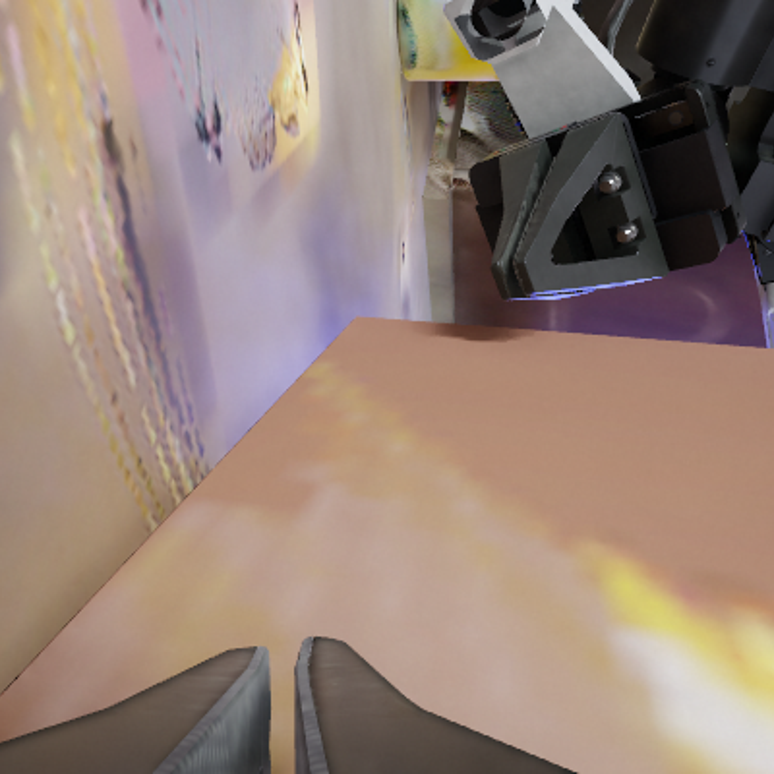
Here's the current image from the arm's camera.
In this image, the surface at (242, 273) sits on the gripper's left.
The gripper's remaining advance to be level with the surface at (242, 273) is 25.3 centimetres.
